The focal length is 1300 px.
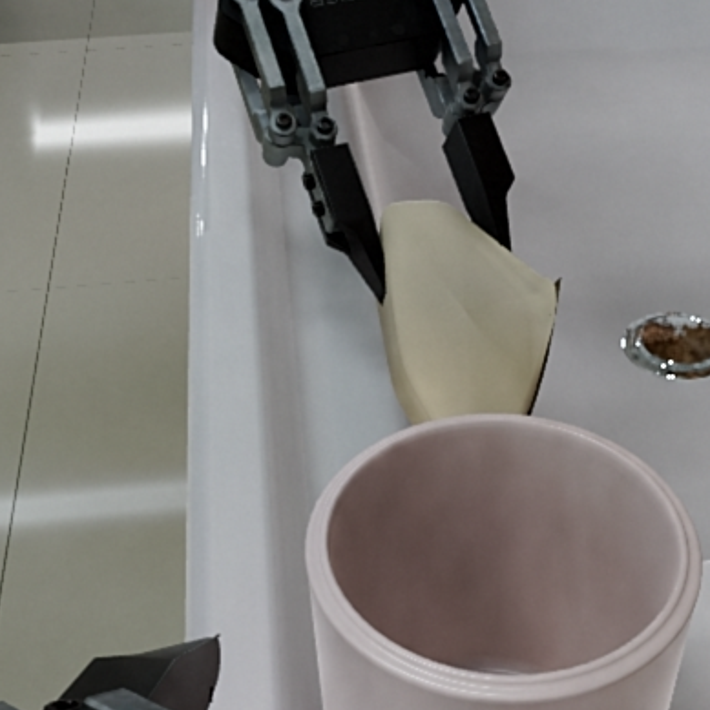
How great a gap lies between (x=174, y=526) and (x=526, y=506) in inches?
48.06

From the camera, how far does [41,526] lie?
1507 millimetres

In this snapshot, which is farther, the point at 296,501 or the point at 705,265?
the point at 705,265

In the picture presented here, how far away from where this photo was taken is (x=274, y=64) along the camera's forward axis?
0.423 m

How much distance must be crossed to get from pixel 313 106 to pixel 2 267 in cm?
159.9

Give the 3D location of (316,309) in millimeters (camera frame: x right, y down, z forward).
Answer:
(-14, -17, 495)

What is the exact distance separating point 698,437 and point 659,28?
0.351 metres

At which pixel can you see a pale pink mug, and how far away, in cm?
(455,577), 32.9 cm

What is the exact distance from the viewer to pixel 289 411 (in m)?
0.434

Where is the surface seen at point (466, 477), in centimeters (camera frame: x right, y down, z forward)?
(2.7, 2.9, 30.9)

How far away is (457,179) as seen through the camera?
1.484 feet

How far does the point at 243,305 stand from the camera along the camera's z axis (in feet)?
1.495

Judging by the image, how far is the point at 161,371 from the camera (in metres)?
1.730

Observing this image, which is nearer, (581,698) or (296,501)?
(581,698)

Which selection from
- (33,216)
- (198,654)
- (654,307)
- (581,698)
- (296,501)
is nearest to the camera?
(198,654)

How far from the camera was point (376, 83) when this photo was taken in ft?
2.838

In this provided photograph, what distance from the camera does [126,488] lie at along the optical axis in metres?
1.552

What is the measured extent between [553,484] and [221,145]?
11.31 inches
